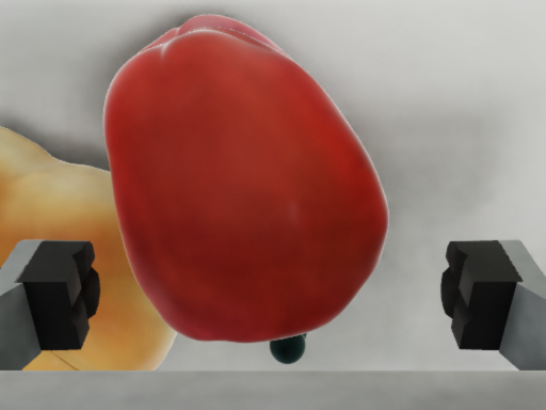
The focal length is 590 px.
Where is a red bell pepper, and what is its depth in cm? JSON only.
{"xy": [252, 190], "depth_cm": 12.8}
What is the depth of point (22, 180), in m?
0.165
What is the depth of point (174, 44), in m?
0.135
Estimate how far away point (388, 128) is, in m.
0.178
